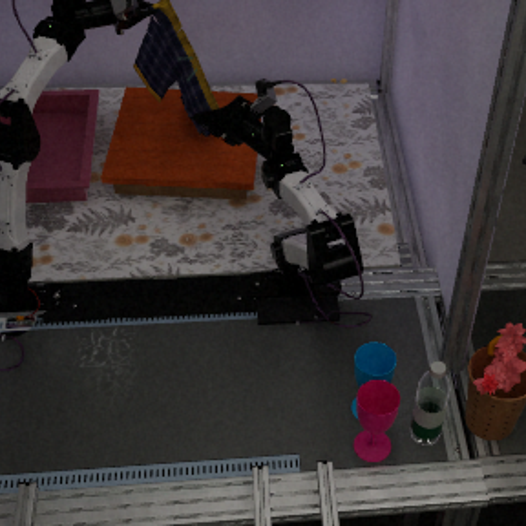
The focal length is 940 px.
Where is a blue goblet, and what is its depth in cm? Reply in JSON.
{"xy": [373, 357], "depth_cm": 185.2}
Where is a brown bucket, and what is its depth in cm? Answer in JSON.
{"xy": [506, 386], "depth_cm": 178.7}
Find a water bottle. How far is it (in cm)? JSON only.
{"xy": [426, 430], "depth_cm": 181.9}
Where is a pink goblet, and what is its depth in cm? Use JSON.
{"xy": [382, 399], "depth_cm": 179.7}
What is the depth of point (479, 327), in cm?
208.3
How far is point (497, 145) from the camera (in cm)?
153.4
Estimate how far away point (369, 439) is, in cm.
185.9
